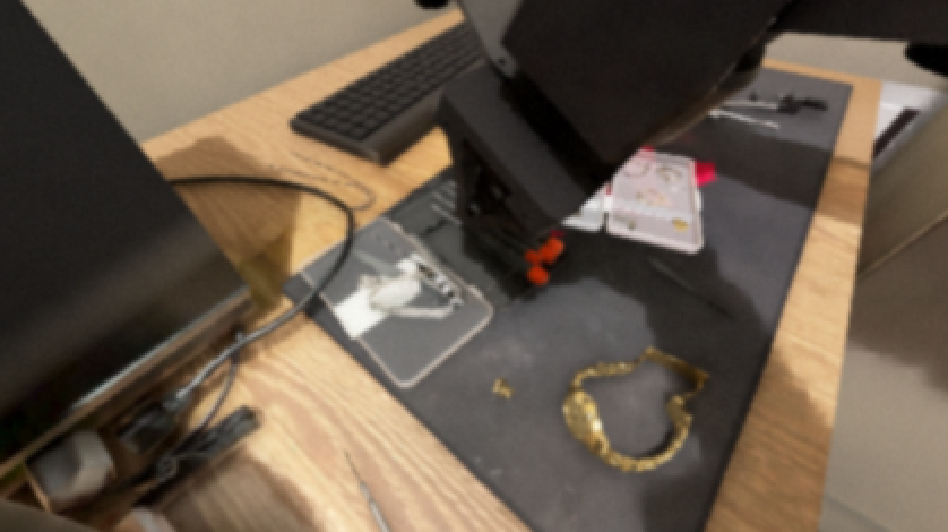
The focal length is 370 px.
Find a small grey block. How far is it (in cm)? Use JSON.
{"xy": [73, 467], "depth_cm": 17.0}
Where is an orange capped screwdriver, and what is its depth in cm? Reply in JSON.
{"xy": [512, 259], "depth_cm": 25.5}
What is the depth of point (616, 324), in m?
0.233
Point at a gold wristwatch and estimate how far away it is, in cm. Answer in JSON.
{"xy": [589, 433], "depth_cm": 17.3}
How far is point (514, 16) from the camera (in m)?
0.111
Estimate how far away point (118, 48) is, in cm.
37.5
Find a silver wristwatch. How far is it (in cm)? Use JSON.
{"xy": [406, 284], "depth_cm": 24.5}
